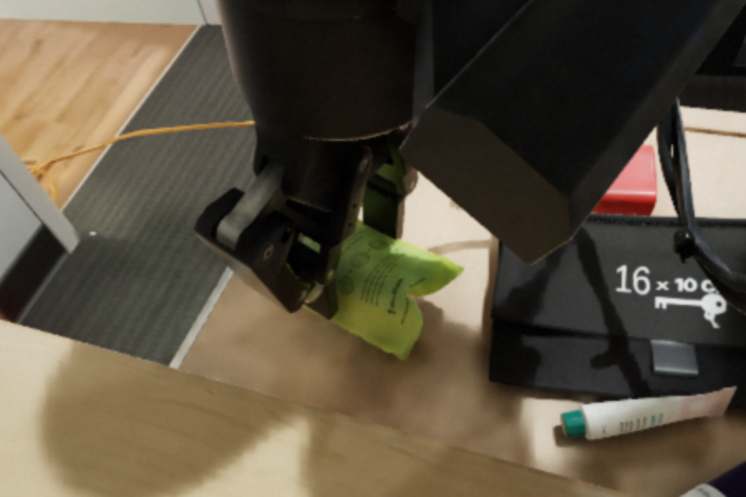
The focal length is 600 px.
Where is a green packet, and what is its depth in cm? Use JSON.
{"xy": [370, 295], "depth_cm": 29.0}
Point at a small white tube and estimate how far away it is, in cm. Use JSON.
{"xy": [614, 411], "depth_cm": 25.8}
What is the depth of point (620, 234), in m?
0.308
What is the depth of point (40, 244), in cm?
130.0
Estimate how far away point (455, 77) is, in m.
0.116
